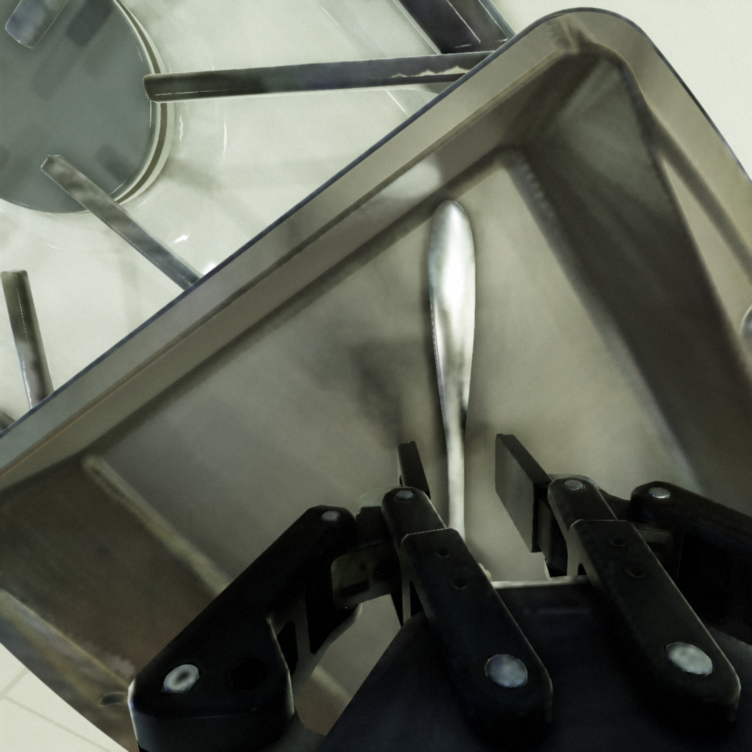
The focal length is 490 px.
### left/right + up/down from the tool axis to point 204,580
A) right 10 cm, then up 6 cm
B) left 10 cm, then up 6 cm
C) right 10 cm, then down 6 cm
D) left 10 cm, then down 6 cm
D

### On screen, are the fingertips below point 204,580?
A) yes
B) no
B

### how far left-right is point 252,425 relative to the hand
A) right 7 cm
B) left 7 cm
B

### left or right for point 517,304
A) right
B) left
A

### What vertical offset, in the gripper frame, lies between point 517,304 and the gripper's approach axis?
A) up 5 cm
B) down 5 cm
A

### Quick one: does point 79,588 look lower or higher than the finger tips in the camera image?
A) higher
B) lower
B

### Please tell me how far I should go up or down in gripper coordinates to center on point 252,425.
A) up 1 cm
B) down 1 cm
A

